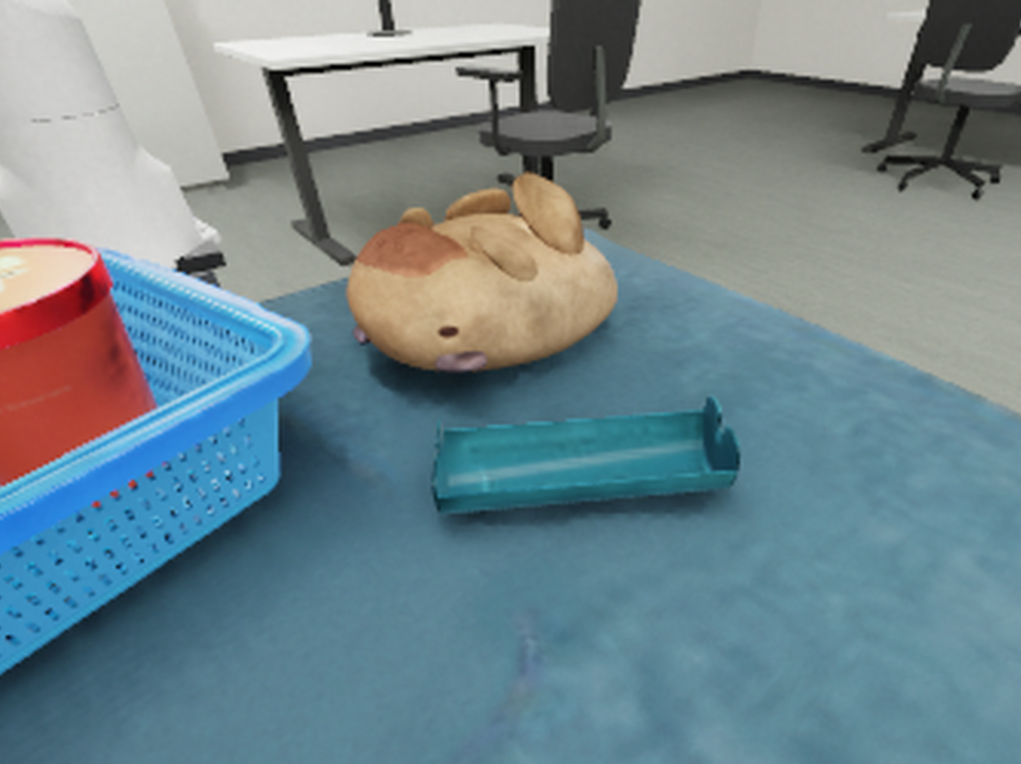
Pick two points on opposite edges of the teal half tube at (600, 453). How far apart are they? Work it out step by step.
Actual span ~ 18.0 cm
Endpoints: (434, 469), (739, 441)
Apparent span = sqrt((739 - 434)**2 + (469 - 441)**2) = 306 px
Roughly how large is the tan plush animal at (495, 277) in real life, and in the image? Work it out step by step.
Actual span ~ 19.7 cm
Endpoints: (355, 320), (594, 247)
Apparent span = sqrt((594 - 355)**2 + (320 - 247)**2) = 250 px
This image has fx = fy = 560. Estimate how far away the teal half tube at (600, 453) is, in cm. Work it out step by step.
Distance = focal length * actual span / apparent span = 560 * 18.0 / 306 = 32.9 cm
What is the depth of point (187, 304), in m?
0.336
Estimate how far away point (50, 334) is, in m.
0.273
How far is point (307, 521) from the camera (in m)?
0.330
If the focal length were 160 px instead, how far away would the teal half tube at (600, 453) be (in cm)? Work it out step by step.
Distance = focal length * actual span / apparent span = 160 * 18.0 / 306 = 9.4 cm
